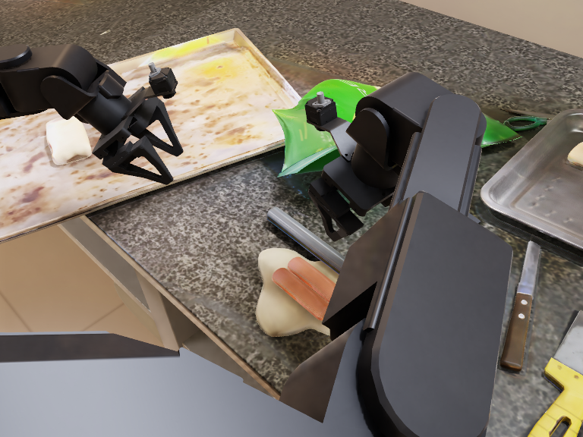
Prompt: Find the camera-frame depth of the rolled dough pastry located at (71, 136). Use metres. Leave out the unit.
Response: 1.108

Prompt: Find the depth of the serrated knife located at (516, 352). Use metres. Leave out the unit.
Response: 0.720

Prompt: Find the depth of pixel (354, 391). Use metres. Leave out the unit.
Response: 0.348

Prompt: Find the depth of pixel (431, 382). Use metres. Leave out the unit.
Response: 0.348

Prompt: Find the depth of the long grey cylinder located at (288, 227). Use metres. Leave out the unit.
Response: 0.890

